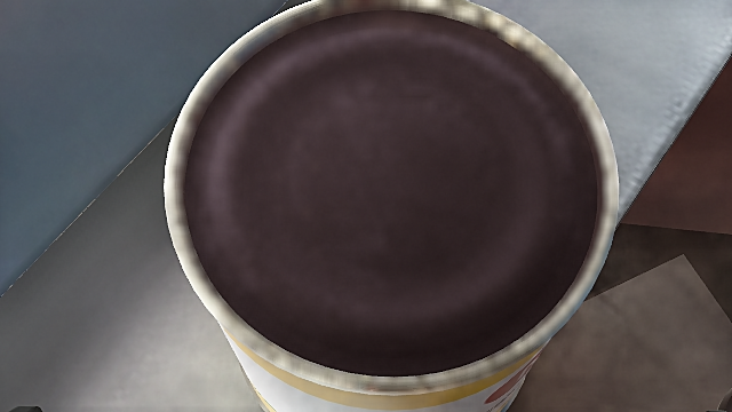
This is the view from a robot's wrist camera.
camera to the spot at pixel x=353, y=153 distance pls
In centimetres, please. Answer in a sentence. It's 13.9 cm away.
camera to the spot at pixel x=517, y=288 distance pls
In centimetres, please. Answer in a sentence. It's 12.8 cm away.
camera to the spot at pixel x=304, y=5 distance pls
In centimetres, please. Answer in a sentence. It's 15.0 cm away.
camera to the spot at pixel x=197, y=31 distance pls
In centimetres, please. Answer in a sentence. It's 19.1 cm away.
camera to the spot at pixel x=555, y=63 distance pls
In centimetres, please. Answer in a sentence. It's 14.4 cm away.
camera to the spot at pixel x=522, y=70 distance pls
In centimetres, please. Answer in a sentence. It's 14.7 cm away.
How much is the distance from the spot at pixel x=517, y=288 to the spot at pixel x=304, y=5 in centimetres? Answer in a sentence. It comes to 6.4 cm.
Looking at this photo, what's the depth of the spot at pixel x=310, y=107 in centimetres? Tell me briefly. Looks like 14.4 cm.
